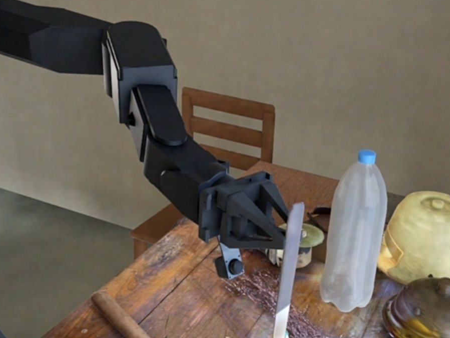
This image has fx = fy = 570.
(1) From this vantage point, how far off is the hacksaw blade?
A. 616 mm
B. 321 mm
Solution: A
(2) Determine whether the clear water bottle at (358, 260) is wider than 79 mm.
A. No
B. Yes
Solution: B
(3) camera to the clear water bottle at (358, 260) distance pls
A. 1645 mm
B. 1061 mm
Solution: B
